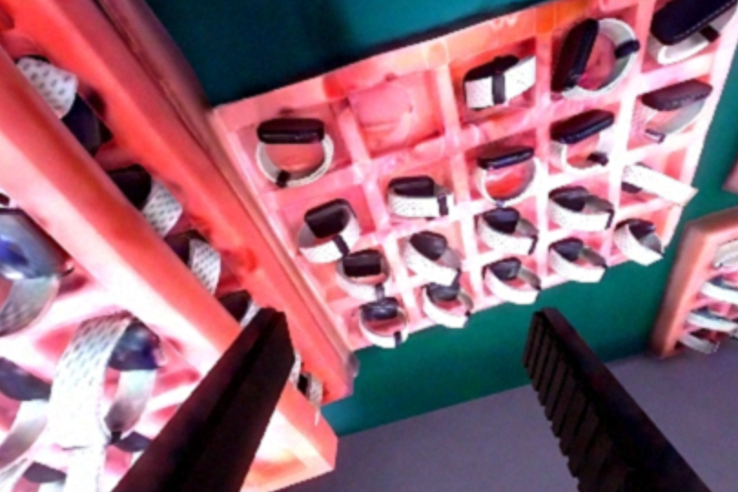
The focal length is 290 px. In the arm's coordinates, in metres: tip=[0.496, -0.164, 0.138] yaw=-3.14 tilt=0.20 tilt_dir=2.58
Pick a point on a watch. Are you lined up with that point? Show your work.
Watch: pixel (17, 263)
Going straight down, the gripper lands at: (369, 149)
Error right in the picture ≈ -0.182 m
Error up in the picture ≈ -0.013 m
Picture right, in the arm's axes = (cos(yaw), sin(yaw)) = (cos(-3.14), sin(-3.14)) = (-1.000, -0.002)
Picture up, in the arm's axes = (-sin(yaw), cos(yaw)) = (0.002, -1.000)
Move = error right × picture right + error up × picture up = -0.182 × (-1.000, -0.002) + (-0.013) × (0.002, -1.000) = (0.182, 0.013) m
Target = tip + move = (0.496, -0.164) + (0.182, 0.013) = (0.678, -0.151) m
Length of the move = √(0.182² + 0.013²) = 0.182 m
Lined up (within 0.02 m)? 0.182 ≥ 0.02, so no
